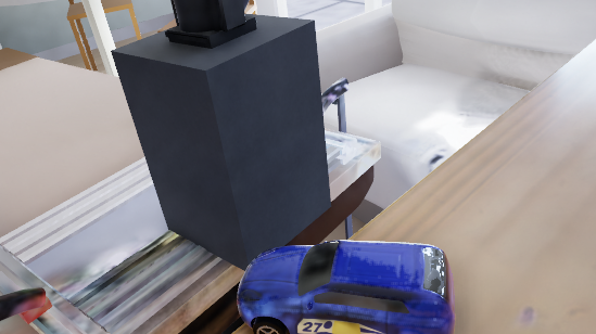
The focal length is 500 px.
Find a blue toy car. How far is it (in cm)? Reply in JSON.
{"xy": [407, 298], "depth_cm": 13.8}
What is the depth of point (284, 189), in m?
0.516
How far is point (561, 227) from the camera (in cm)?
18.6
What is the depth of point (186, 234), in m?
0.572
